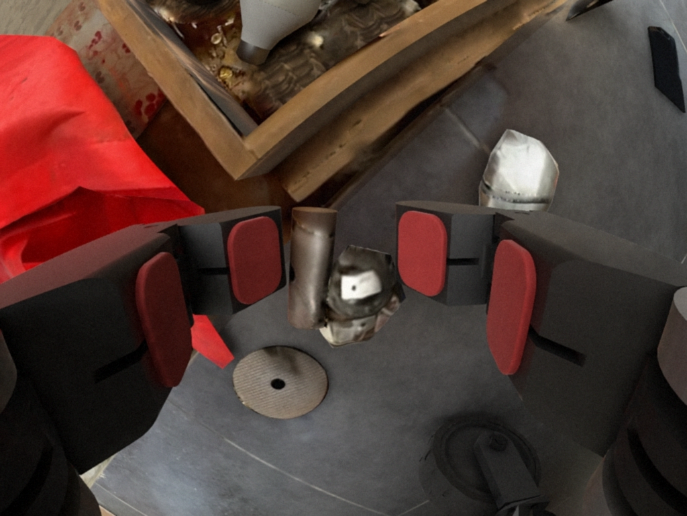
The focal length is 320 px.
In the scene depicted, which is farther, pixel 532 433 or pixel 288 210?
pixel 532 433

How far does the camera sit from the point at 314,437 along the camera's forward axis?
33.9cm

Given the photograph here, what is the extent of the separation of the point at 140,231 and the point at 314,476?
409 millimetres

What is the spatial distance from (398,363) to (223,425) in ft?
0.73

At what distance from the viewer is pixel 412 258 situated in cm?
13.8

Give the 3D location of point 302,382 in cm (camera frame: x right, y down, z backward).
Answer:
(-4.1, 12.7, -30.8)

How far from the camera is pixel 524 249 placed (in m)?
0.07

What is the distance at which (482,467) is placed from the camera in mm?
246

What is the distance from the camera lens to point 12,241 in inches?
5.83

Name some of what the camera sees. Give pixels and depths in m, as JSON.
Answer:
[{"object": "black phone", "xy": [664, 87], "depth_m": 0.212}, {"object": "grey cutting disc", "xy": [280, 389], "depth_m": 0.310}, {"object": "grey metallic cylinder", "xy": [316, 285], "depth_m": 0.148}]

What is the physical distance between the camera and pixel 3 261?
147 millimetres

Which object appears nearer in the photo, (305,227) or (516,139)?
(305,227)

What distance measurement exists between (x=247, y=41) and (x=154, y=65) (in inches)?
3.01

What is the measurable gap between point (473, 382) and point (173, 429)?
1.241 ft

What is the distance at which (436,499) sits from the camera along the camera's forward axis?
24.3 centimetres

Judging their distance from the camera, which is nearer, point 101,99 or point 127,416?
point 127,416

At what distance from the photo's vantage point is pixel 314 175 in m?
0.27

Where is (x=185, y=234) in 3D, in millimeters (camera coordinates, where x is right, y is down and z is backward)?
(-61, -9, -113)
